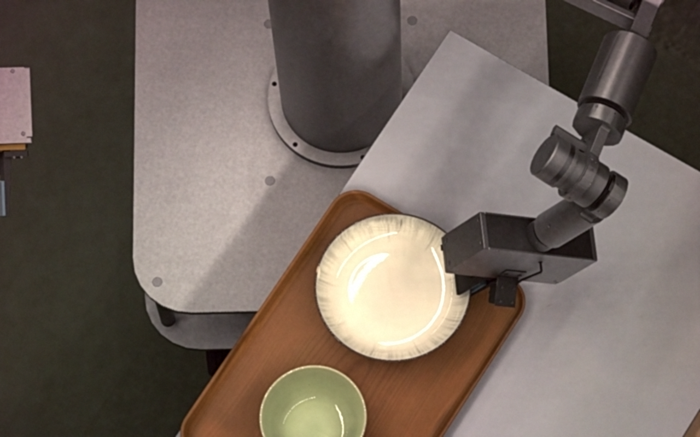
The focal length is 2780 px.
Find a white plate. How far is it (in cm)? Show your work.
Location: (397, 255)
Edge pixels: (359, 219), (419, 357)
Size in pixels = √((419 − 359)² + (357 − 219)²) = 150 px
Actual size ≈ 17.9 cm
Distance = focal length × actual size / size in pixels = 2780 × 17.9 / 150 = 331.7 cm
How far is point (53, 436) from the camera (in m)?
3.889
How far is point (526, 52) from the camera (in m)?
3.613
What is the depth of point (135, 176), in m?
3.569
